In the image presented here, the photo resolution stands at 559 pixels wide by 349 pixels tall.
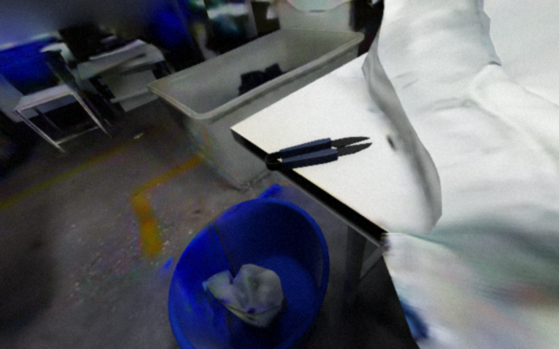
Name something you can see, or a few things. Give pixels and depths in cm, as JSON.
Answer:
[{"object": "thread snips", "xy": [311, 149], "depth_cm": 22.7}, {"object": "pale cloth", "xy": [265, 304], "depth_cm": 70.4}]

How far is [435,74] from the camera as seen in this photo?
197mm

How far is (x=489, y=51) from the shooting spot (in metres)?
0.182

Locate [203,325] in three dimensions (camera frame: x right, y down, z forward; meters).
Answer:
(-0.267, 0.526, 0.780)

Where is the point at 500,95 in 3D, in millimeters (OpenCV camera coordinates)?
(157, -56, 159)

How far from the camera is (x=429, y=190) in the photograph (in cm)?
16.7

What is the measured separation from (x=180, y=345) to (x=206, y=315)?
0.799ft

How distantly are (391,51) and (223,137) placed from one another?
1.001 meters

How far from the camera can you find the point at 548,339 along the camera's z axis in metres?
0.088

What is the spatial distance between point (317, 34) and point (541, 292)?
204.4 centimetres

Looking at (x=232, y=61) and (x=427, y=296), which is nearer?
(x=427, y=296)

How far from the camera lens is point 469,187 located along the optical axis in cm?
13.0

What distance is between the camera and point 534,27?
0.160m

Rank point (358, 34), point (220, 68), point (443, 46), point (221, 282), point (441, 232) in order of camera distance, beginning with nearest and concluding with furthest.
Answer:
1. point (441, 232)
2. point (443, 46)
3. point (221, 282)
4. point (358, 34)
5. point (220, 68)

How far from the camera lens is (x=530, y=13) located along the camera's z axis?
0.536ft

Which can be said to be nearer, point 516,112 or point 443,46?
point 516,112

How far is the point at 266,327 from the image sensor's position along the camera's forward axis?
2.949ft

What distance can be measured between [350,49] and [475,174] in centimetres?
159.9
